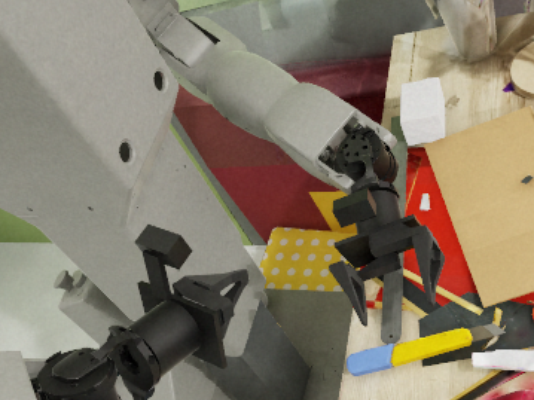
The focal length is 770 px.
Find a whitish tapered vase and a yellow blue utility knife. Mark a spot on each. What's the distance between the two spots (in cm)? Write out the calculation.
Whitish tapered vase: at (473, 9), depth: about 114.5 cm
Yellow blue utility knife: at (387, 354), depth: about 97.9 cm
Offset across the image: about 52.4 cm
Depth offset = 114.5 - 97.9 = 16.6 cm
Distance = sqrt(offset across the image^2 + depth offset^2) = sqrt(52.4^2 + 16.6^2) = 55.0 cm
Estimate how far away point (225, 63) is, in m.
1.122
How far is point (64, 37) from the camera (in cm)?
81.9
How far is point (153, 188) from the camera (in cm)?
107.4
